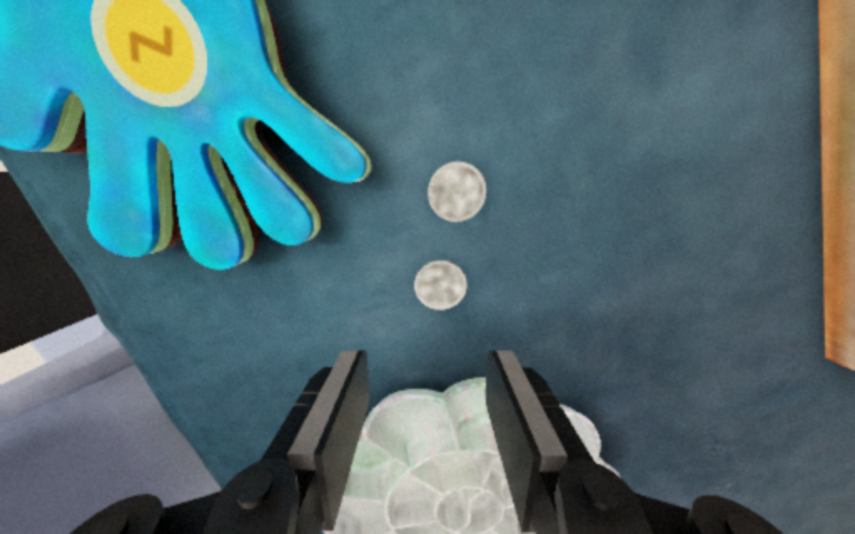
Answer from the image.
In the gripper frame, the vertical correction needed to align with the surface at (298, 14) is 11.8 cm up.
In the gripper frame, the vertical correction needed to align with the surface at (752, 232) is 3.8 cm up.
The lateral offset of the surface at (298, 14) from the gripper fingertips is 4.7 cm left.
